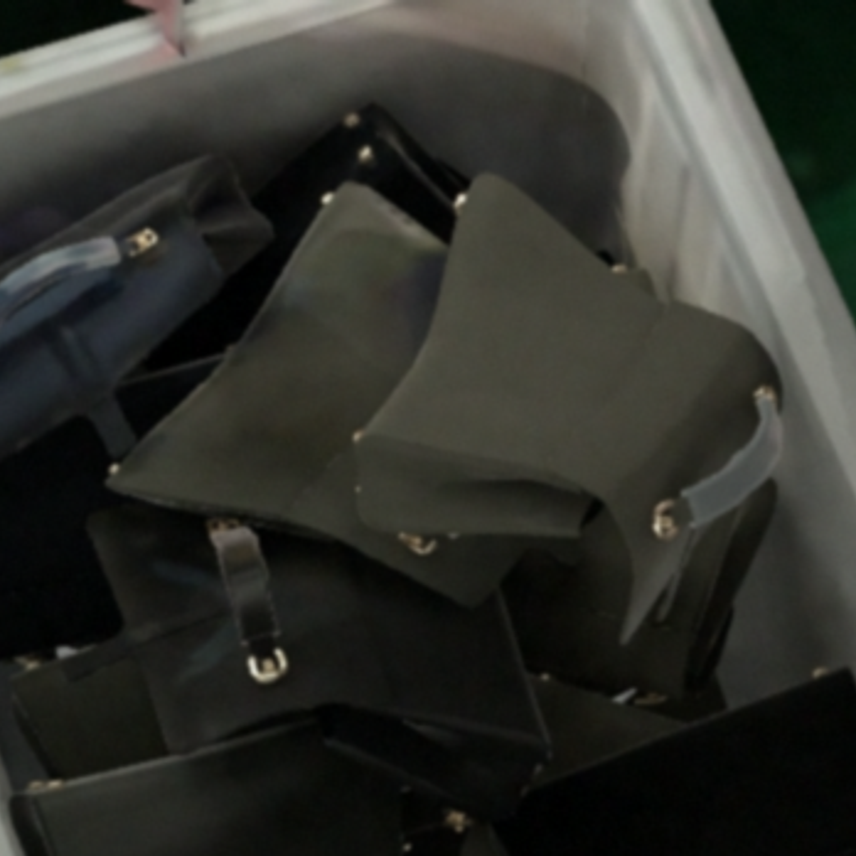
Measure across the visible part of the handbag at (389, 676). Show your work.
Real size ≈ 26.7 cm
Edges: (123, 618), (538, 709)
Size in pixels = sqrt((538 - 123)^2 + (709 - 618)^2) = 425 px
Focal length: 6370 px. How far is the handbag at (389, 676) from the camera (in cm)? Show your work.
Distance from the camera = focal length * real size / size in pixels = 6370 * 26.7 / 425 = 400.2 cm
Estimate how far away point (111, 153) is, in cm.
416.4
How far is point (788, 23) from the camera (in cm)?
477.6
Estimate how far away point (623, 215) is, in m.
4.27
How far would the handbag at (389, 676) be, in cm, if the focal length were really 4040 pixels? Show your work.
Distance from the camera = focal length * real size / size in pixels = 4040 * 26.7 / 425 = 253.8 cm
